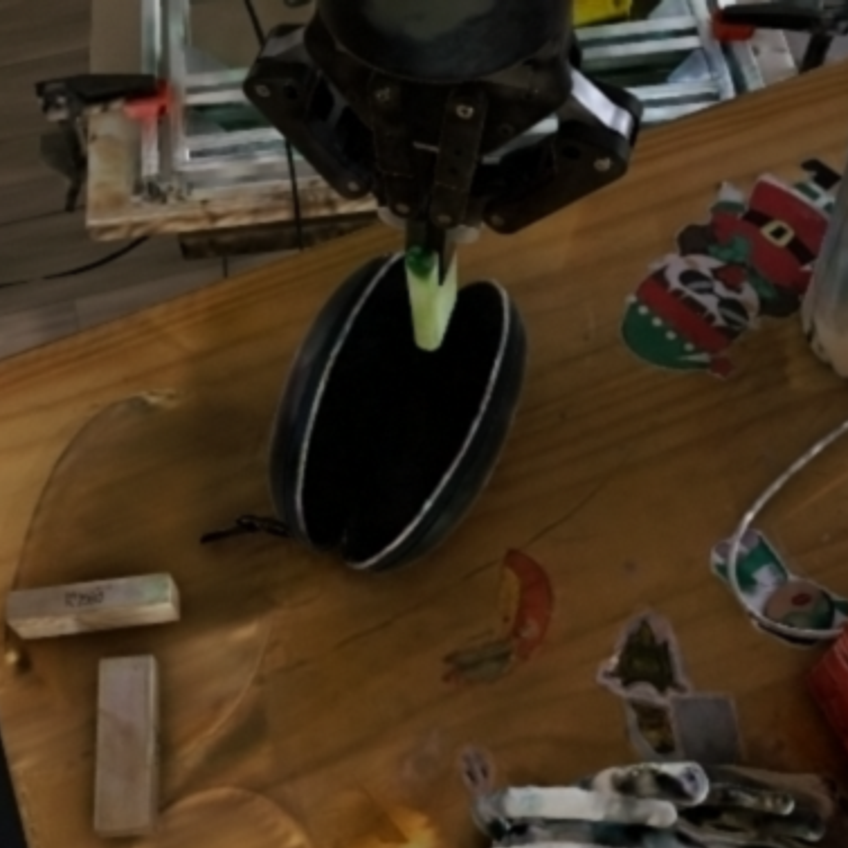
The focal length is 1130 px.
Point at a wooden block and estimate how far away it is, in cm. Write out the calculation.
Position in the image: (154, 588)
Edges: (7, 616), (179, 595)
Size in pixels = √((179 − 7)² + (616 − 595)²) = 173 px
Actual size ≈ 7.8 cm
Depth = focal length × actual size ÷ size in pixels = 1130 × 7.8 ÷ 173 = 50.9 cm
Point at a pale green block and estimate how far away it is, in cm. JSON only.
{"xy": [437, 316], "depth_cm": 45.0}
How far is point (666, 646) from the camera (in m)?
0.504
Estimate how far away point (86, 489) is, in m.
0.567
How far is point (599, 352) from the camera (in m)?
0.579
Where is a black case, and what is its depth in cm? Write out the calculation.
Position in the image: (367, 475)
Edges: (286, 380), (487, 483)
Size in pixels = √((487 − 286)² + (483 − 380)²) = 226 px
Actual size ≈ 10.1 cm
Depth = focal length × actual size ÷ size in pixels = 1130 × 10.1 ÷ 226 = 50.5 cm
